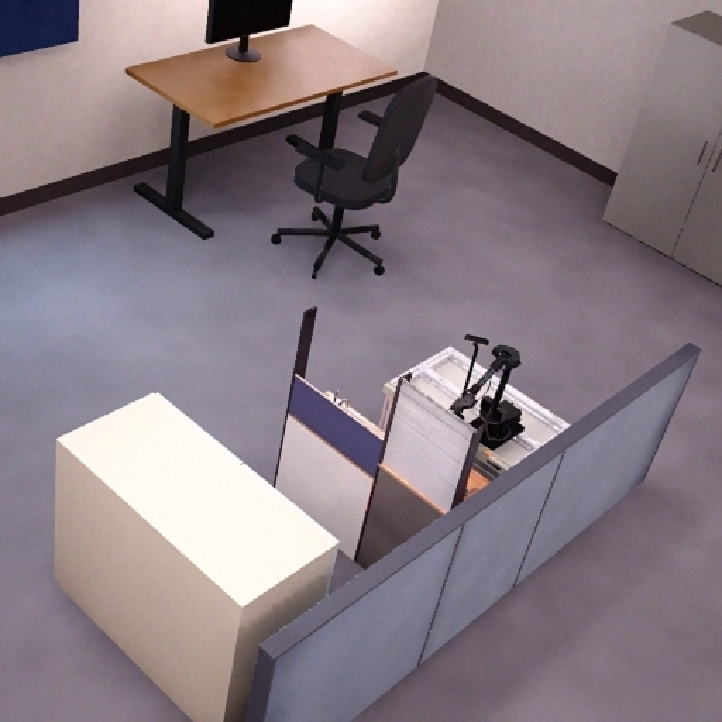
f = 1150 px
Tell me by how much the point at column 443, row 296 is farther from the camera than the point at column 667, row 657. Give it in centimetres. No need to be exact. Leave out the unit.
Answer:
170
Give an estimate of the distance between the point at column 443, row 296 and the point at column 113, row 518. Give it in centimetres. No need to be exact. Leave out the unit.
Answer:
284
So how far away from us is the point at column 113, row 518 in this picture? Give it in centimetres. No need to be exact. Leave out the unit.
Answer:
364
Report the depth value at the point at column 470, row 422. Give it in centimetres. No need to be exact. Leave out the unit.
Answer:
442
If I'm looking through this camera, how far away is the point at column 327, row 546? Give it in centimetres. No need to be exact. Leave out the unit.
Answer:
354
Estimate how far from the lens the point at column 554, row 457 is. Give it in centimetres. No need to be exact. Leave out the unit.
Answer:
402
